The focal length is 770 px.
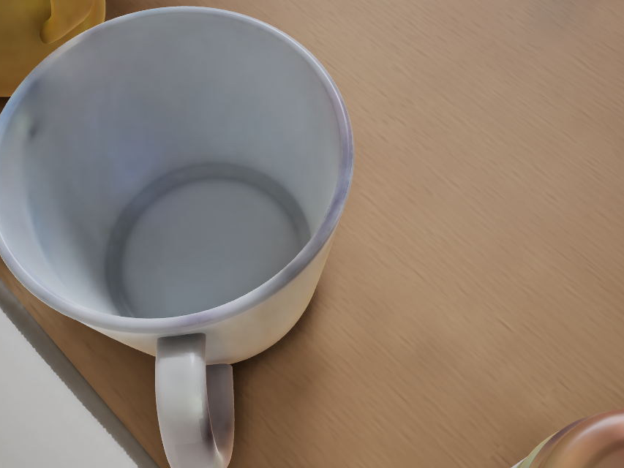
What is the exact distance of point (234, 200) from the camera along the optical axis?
0.298 m

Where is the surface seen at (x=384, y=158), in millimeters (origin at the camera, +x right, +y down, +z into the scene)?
(29, -30, 310)

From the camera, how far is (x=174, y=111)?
0.902 feet

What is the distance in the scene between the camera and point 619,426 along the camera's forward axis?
0.508 feet

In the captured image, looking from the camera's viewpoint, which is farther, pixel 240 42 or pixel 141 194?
pixel 141 194

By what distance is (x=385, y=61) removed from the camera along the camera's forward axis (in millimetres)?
330

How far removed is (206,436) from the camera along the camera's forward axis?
0.642ft

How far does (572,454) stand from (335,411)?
124 mm

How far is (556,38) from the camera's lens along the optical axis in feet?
1.086

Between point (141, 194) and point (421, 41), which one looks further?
point (421, 41)

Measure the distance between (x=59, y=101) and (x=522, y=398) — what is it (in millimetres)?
183

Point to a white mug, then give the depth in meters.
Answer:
(148, 158), 0.288 meters

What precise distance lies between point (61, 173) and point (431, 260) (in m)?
0.136

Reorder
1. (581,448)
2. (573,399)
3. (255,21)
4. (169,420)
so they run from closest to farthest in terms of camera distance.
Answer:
(581,448)
(169,420)
(255,21)
(573,399)

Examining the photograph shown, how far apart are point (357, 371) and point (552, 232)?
0.299 ft

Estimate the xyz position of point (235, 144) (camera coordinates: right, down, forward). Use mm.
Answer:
(-29, -33, 289)

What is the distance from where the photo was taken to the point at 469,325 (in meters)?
0.279

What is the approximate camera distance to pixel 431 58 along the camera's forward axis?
0.329 metres
